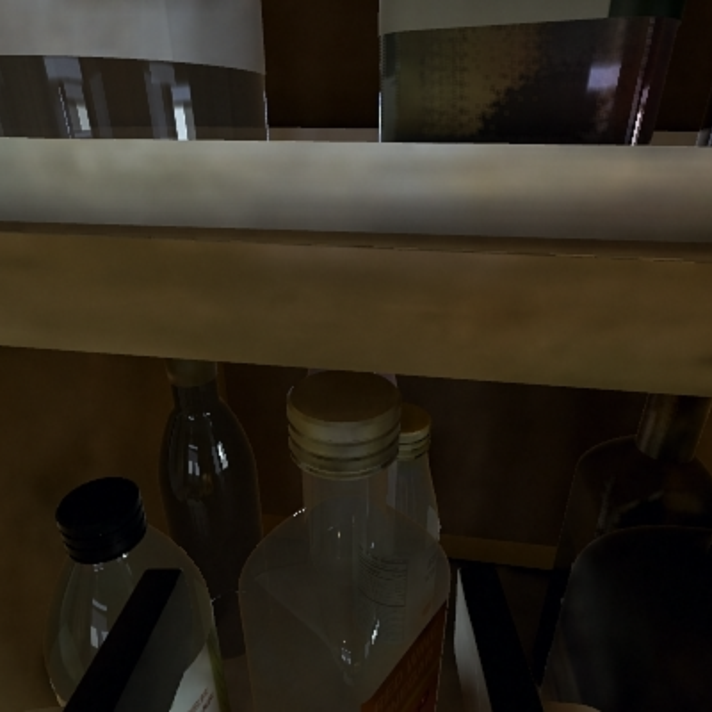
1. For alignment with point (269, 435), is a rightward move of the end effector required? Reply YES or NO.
NO
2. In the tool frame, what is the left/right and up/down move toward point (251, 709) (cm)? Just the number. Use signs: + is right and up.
-6, -21
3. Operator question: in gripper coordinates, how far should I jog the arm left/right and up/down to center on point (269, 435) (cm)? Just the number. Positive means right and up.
-7, -10
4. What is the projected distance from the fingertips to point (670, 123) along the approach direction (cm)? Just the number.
22
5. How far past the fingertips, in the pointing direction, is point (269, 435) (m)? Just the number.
0.29
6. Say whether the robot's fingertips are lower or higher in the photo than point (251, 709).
higher
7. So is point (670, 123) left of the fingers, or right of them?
right
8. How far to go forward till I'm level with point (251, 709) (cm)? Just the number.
14
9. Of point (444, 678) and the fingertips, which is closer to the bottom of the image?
point (444, 678)
